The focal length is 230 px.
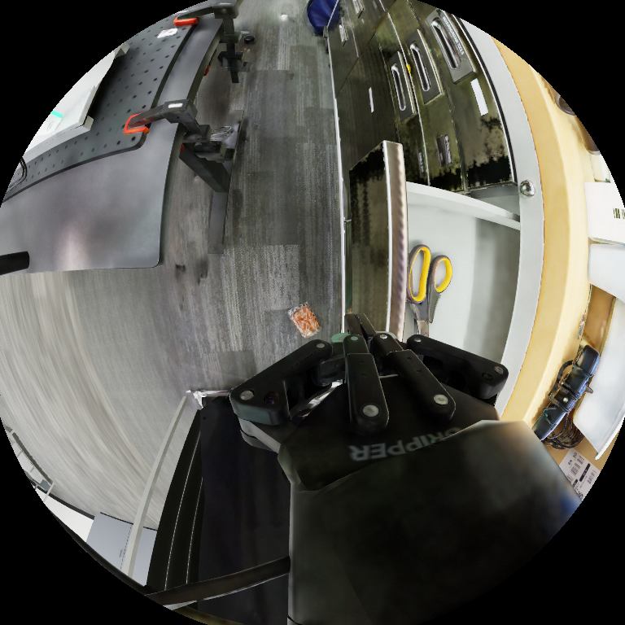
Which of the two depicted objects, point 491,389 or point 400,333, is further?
point 400,333

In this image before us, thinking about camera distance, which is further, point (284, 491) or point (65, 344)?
point (65, 344)

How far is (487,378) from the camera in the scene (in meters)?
0.074

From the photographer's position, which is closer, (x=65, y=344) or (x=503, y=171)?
(x=503, y=171)

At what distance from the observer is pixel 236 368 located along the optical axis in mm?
1109

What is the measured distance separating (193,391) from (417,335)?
129.9cm

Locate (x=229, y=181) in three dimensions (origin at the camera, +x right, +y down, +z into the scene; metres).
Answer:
(-0.350, -0.556, 0.807)

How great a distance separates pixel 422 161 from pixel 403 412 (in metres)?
0.437

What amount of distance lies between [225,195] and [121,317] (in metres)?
0.840

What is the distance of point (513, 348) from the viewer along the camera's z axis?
0.203 meters

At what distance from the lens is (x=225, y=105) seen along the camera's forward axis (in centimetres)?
71.9

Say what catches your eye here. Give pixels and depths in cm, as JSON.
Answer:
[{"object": "drawer", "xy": [397, 85], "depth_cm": 29.6}, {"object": "orange packet", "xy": [302, 313], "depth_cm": 107.4}, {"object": "scissors", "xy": [419, 303], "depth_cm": 25.8}]

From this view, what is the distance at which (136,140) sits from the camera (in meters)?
0.160

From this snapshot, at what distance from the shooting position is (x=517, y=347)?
198 millimetres

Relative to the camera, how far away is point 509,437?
0.027 m

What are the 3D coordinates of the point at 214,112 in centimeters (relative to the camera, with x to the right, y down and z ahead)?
(-47.4, -96.6, 72.2)

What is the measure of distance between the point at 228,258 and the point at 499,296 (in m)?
0.984

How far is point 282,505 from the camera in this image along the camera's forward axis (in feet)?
1.900
